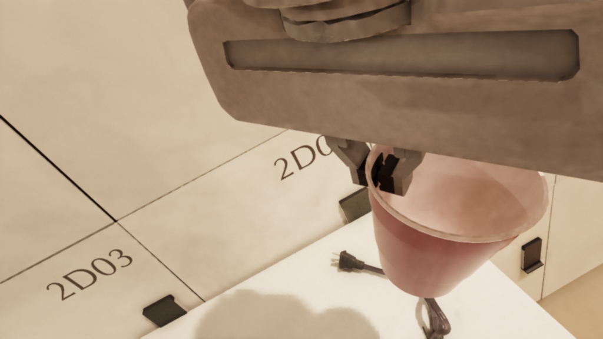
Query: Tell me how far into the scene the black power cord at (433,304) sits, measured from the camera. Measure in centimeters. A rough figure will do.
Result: 34
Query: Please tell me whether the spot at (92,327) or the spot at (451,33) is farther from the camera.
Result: spot at (92,327)
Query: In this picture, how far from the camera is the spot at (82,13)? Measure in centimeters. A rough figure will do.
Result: 30
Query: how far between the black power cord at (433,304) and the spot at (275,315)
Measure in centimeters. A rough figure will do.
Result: 23
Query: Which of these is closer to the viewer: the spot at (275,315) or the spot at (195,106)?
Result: spot at (195,106)
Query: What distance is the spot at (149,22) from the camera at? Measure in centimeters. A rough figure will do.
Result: 32
